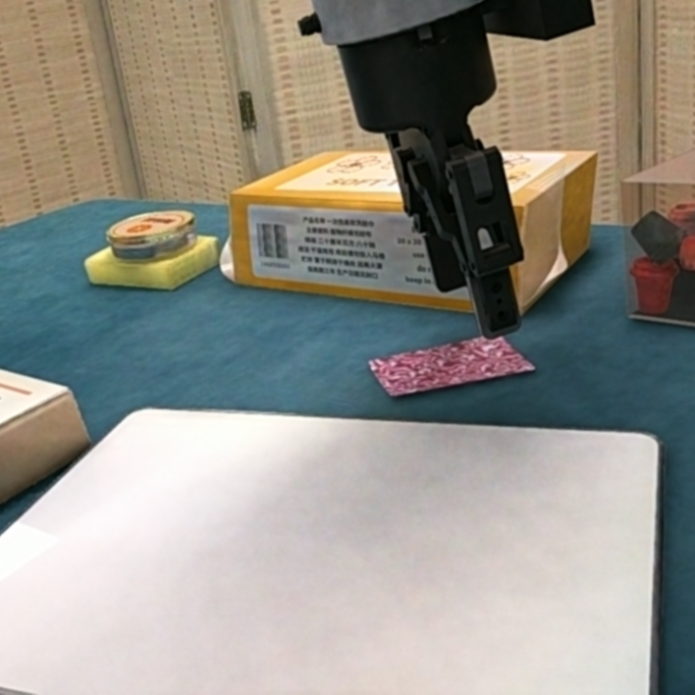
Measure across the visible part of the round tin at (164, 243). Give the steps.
True size ≈ 7.3 cm
Edge pixels: (113, 254), (197, 237)
Size in pixels = sqrt((197 - 113)^2 + (254 - 237)^2) = 86 px
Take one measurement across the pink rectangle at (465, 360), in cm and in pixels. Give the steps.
True size ≈ 8.4 cm
Edge pixels: (378, 377), (517, 351)
Size in pixels = sqrt((517 - 378)^2 + (377 - 351)^2) = 141 px
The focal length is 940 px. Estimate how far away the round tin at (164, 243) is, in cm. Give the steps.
Depth = focal length * true size / size in pixels = 940 * 7.3 / 86 = 79.8 cm
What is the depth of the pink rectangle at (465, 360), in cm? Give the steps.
Depth = focal length * true size / size in pixels = 940 * 8.4 / 141 = 56.0 cm
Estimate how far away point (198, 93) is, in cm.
130.9
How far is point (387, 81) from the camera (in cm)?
46.0
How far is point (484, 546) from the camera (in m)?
0.379
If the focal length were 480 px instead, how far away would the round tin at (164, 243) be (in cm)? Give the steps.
Depth = focal length * true size / size in pixels = 480 * 7.3 / 86 = 40.7 cm
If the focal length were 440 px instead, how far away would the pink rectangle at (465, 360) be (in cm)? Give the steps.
Depth = focal length * true size / size in pixels = 440 * 8.4 / 141 = 26.2 cm
